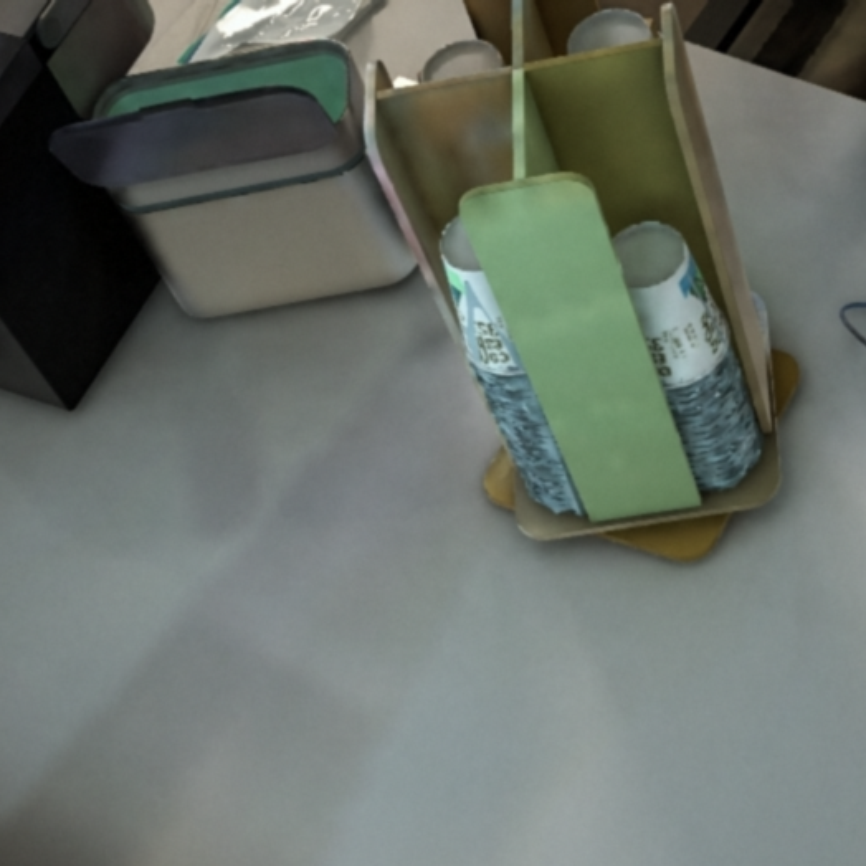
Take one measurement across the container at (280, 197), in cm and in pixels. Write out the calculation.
Actual size: about 24.1 cm
Edges: (202, 61), (254, 308)
Apparent size = sqrt((254 - 202)^2 + (308 - 61)^2) = 252 px
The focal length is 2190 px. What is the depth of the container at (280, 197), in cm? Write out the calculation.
Distance from the camera = focal length * actual size / apparent size = 2190 * 24.1 / 252 = 209.4 cm
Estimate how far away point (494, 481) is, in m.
1.906
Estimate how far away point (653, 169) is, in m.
1.617
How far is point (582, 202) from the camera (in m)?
1.486
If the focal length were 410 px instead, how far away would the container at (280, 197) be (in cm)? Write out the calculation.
Distance from the camera = focal length * actual size / apparent size = 410 * 24.1 / 252 = 39.2 cm
